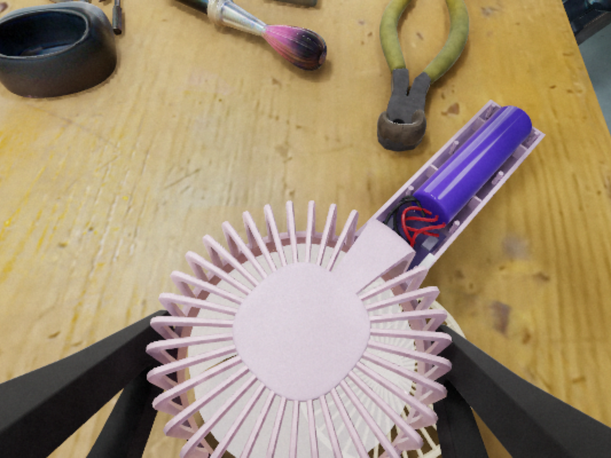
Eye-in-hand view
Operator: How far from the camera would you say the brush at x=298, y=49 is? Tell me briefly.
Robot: That's 19.0 cm.
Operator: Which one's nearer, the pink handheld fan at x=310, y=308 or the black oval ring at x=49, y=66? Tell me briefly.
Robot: Going with the pink handheld fan.
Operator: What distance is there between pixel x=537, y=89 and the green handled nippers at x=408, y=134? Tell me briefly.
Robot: ~8.4 cm
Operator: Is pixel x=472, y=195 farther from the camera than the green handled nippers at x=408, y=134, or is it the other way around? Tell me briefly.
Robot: The green handled nippers at x=408, y=134 sits farther back.
